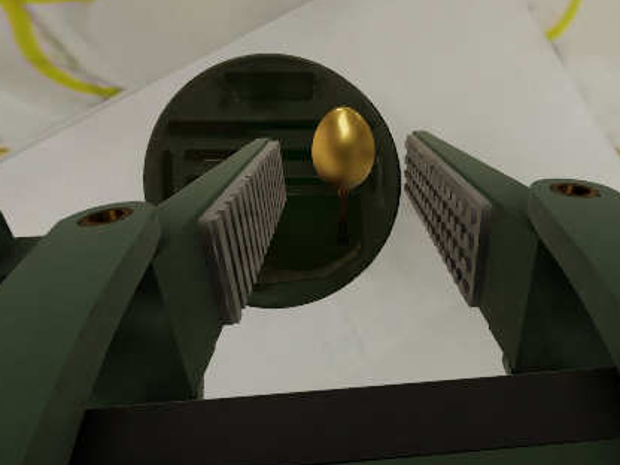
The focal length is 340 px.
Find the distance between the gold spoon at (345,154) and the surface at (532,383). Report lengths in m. 0.128
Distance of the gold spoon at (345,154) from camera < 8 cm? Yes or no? No
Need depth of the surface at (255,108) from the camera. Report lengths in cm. 19.5
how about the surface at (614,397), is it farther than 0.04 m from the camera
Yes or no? No
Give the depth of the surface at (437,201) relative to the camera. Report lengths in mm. 77
